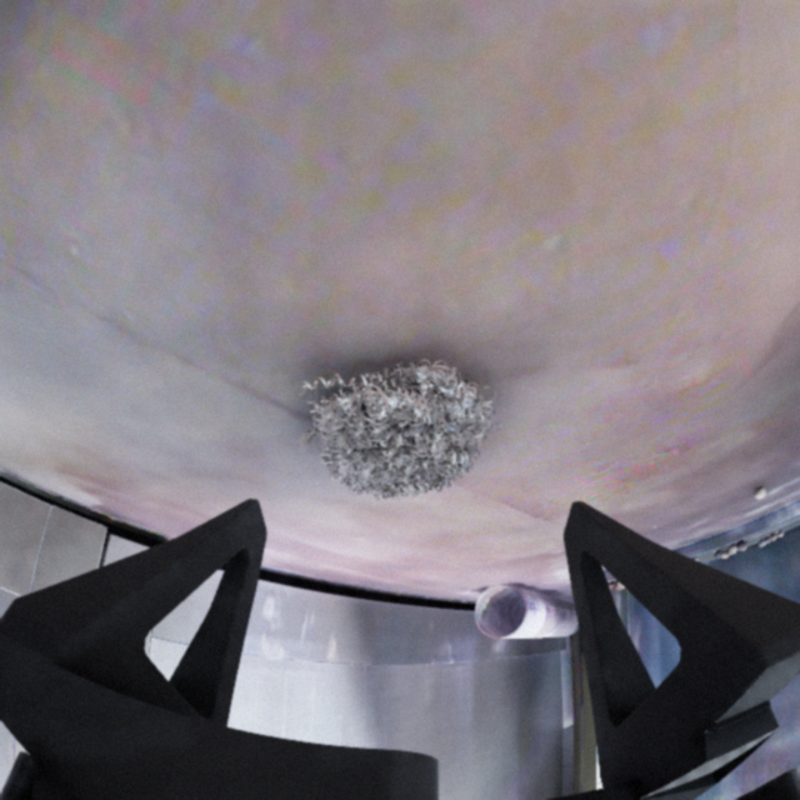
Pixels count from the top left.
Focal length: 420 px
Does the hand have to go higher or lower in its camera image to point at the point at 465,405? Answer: Up
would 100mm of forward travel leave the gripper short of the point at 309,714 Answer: No
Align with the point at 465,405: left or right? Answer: Right
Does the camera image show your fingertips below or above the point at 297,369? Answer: Below
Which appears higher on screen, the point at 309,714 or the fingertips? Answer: The fingertips
